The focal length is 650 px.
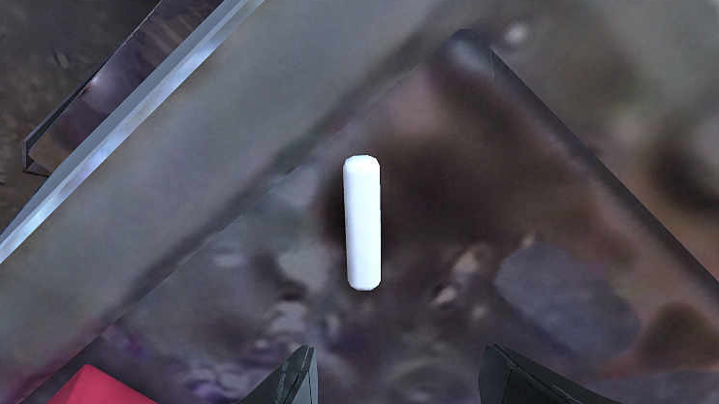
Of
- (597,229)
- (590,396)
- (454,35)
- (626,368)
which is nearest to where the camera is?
(590,396)

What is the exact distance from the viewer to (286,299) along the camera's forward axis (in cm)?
17.5

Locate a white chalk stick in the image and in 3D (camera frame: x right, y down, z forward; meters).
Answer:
(358, 170), at (0.000, -0.007, 0.148)

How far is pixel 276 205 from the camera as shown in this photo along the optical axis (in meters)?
0.160

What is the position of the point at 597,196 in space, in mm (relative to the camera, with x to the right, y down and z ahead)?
(59, -1, 161)

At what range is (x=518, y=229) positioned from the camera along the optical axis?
16.5 cm

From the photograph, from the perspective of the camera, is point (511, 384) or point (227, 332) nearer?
point (511, 384)

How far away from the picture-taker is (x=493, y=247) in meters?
0.168

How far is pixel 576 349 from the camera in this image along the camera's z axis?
0.186 meters

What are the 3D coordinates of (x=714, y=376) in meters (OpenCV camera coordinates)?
(0.105, 0.052, 0.193)

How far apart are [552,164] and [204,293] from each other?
0.313 feet

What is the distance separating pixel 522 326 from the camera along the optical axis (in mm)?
181

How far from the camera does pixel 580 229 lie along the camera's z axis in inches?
6.52

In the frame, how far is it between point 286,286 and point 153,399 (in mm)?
59

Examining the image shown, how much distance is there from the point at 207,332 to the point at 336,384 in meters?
0.041

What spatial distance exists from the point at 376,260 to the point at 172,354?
6.8 centimetres

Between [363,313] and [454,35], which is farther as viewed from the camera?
[363,313]

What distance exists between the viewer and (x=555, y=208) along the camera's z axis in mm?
162
